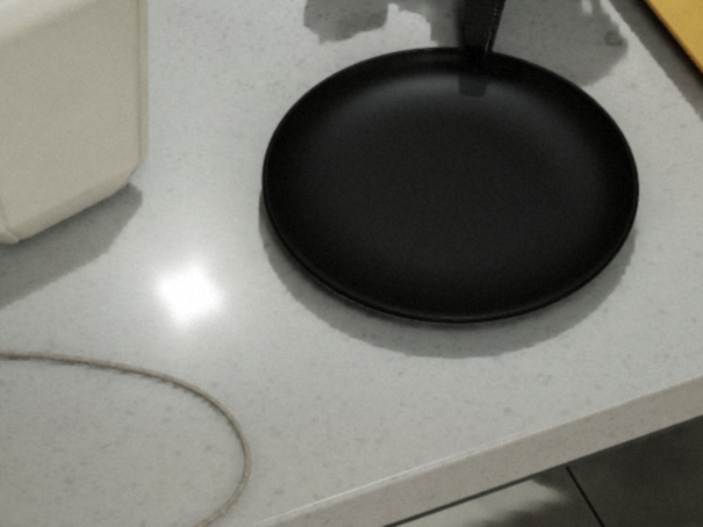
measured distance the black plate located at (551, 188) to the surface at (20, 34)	0.31 m
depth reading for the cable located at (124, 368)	1.49 m
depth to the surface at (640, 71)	1.65 m
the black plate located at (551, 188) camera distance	1.57 m
